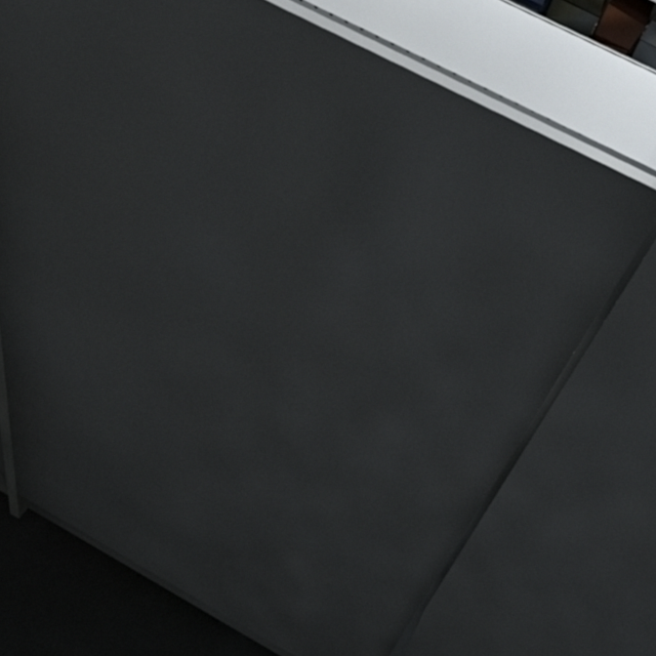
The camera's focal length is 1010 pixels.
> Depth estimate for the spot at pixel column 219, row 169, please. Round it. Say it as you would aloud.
one hundred seventy-four centimetres
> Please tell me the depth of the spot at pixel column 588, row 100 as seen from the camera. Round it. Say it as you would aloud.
one hundred sixty-one centimetres
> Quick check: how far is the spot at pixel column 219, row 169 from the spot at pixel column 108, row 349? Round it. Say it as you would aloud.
sixty-six centimetres
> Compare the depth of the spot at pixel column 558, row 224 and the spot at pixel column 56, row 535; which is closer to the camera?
the spot at pixel column 558, row 224
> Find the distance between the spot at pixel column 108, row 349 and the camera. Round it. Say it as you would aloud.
two hundred twenty-four centimetres
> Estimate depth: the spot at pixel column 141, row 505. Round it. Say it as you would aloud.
two hundred sixty-four centimetres
